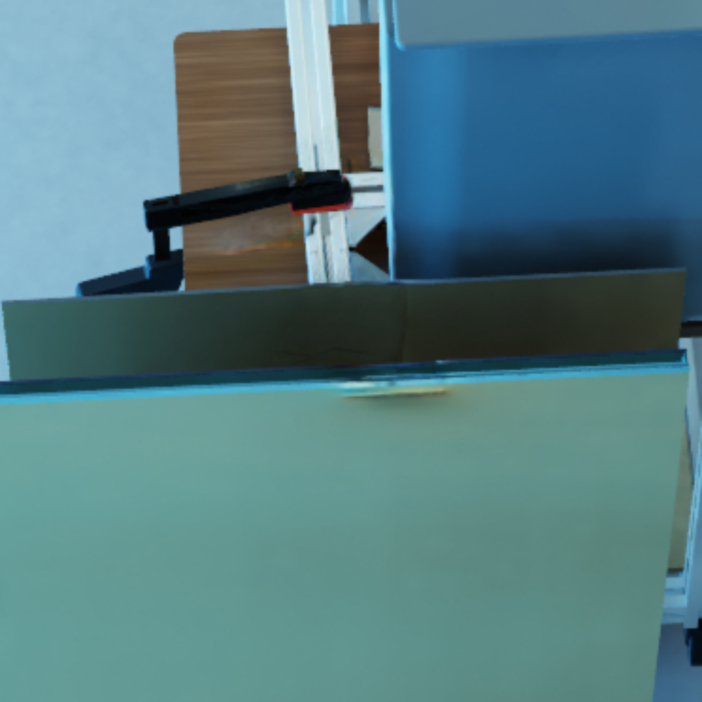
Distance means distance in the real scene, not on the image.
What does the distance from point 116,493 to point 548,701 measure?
0.625 meters

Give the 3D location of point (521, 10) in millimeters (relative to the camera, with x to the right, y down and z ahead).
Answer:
(148, -296, 4233)

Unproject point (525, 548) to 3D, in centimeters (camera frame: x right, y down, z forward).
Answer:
(16.7, 18.8, 465.8)

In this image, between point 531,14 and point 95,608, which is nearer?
point 531,14

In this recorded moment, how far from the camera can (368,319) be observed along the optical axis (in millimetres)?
4520

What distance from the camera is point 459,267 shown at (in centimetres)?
452.1

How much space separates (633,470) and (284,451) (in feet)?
1.087

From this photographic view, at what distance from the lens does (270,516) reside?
4577 mm

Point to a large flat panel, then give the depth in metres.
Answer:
(167, 580), 4.672 metres

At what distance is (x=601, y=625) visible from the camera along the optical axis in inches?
188.99

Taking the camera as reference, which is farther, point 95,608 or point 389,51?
point 95,608

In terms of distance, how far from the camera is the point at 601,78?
14.043 ft

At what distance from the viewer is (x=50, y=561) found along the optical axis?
182.19 inches

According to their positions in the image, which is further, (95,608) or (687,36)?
(95,608)

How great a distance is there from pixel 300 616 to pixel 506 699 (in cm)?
28.6

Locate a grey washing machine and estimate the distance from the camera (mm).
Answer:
(606, 148), 4371 mm

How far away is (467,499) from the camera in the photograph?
4.571 metres

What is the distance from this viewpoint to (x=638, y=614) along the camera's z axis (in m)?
4.785

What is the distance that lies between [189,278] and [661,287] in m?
0.470
